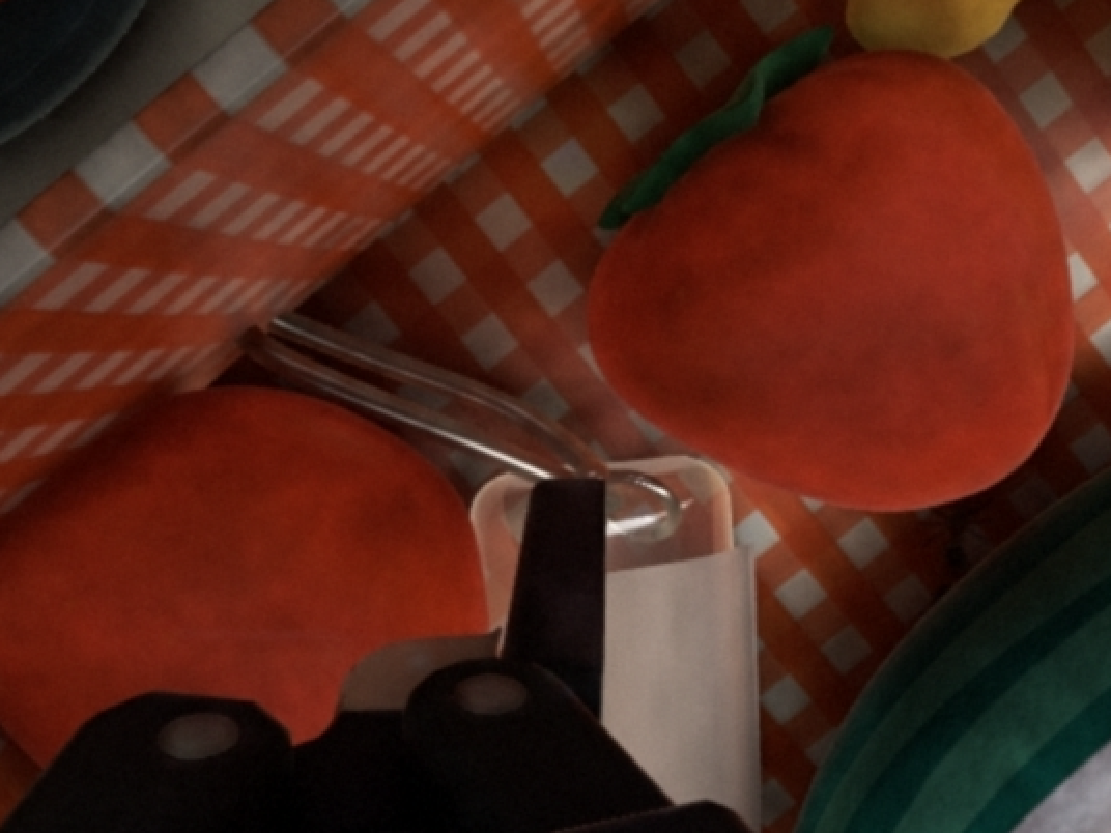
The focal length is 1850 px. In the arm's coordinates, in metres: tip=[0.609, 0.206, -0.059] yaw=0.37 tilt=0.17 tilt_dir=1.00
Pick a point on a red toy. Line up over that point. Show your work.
Red toy: at (821, 245)
Spot straight below the gripper: (856, 468)
Gap right in the image ~ -0.006 m
Gap up in the image ~ 0.025 m
Image right, in the arm's axes = (cos(yaw), sin(yaw)) = (cos(0.37), sin(0.37)) = (0.932, 0.362)
Image up, in the arm's axes = (-sin(yaw), cos(yaw)) = (-0.362, 0.932)
Move = gap right * image right + gap up * image up = -0.006 * (0.932, 0.362) + 0.025 * (-0.362, 0.932) = (-0.015, 0.021) m
Goal = tip + move = (0.609, 0.206) + (-0.015, 0.021) = (0.594, 0.227) m
Distance to move = sqrt((-0.015)**2 + 0.021**2) = 0.026 m
Already lined up (within 0.02 m)? 0.026 >= 0.02, so no
